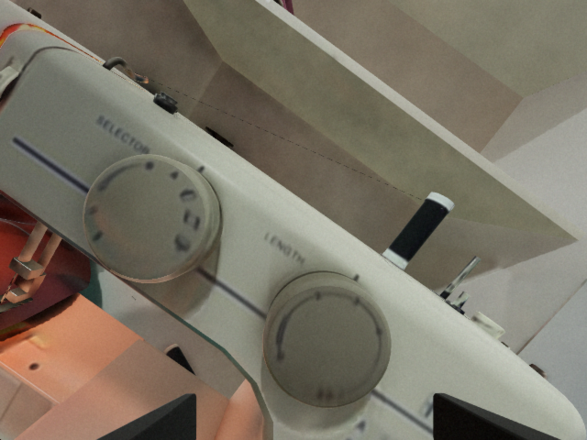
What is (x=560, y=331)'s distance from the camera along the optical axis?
31.6cm

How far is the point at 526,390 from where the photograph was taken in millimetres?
95

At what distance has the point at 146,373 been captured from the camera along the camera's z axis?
0.203 metres

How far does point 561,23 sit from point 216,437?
95.4 cm

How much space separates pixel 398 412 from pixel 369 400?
12 mm

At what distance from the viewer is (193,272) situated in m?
0.094

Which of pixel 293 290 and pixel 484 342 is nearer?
pixel 293 290

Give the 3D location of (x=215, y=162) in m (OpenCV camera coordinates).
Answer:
(-0.031, -0.023, 0.097)

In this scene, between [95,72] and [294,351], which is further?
[95,72]

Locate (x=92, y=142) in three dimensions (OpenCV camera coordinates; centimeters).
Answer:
(-7.7, -3.0, 9.4)

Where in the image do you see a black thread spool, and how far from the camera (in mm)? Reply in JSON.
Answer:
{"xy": [429, 223], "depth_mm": 167}

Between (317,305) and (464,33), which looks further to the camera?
(464,33)

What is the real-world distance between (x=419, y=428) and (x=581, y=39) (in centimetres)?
88.6

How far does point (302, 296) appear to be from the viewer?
0.079 metres

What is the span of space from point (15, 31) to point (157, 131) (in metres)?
0.067

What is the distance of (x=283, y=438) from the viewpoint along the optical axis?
0.094 metres

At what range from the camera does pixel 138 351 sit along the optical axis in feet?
0.706

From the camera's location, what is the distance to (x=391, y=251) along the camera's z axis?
6.88 inches
